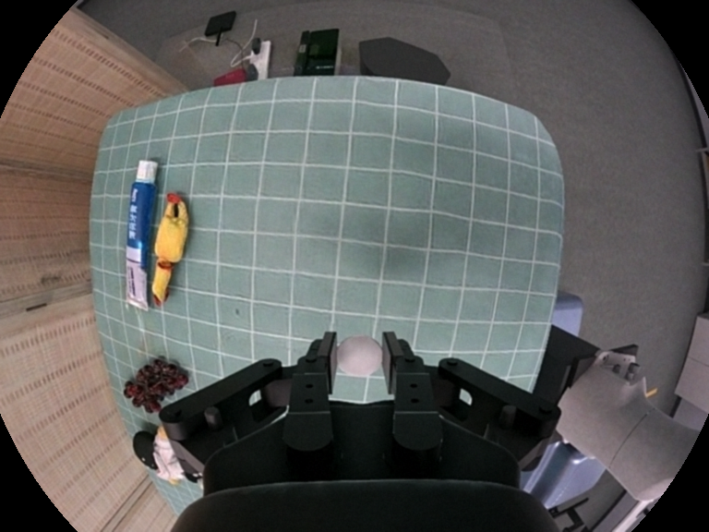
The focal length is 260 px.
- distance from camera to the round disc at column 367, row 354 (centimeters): 15.1
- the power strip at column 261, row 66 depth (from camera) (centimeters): 91.2
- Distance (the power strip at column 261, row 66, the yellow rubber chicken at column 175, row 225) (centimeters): 110.8
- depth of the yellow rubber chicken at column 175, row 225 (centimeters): 25.3
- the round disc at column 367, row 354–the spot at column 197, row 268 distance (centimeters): 24.6
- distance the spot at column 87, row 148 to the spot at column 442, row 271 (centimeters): 86.8
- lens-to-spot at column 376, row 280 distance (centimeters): 28.1
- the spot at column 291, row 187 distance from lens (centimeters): 27.2
